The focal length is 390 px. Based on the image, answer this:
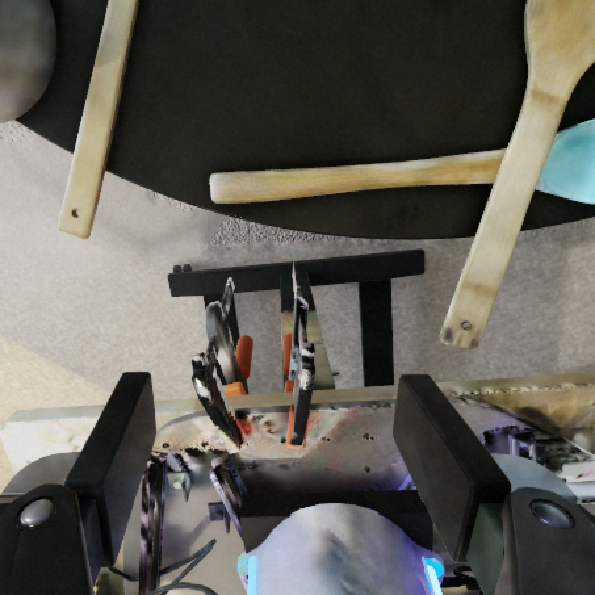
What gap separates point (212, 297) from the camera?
1.02 meters

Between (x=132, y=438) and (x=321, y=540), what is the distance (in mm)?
315

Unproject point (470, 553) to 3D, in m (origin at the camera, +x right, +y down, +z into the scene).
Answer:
(0.030, 0.047, 0.082)

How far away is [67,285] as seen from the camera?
3.491 feet

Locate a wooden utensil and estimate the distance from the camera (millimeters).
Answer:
(574, 26), 252 millimeters

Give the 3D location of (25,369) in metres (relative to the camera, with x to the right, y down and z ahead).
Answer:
(-0.887, 0.226, 1.158)

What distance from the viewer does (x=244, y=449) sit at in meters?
0.40

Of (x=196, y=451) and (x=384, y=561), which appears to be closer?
(x=384, y=561)

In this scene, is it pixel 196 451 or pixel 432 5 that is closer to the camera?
pixel 432 5

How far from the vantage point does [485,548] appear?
7.7 cm

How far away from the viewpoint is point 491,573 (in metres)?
0.07

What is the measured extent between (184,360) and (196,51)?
3.403 ft

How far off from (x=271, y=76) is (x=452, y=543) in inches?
10.70

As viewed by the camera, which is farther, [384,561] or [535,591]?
[384,561]

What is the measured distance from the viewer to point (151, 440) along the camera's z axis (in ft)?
0.34

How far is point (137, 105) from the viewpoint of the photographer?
25.8 centimetres

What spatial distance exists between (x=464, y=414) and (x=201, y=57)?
37.6cm

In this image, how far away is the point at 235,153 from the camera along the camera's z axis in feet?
0.91
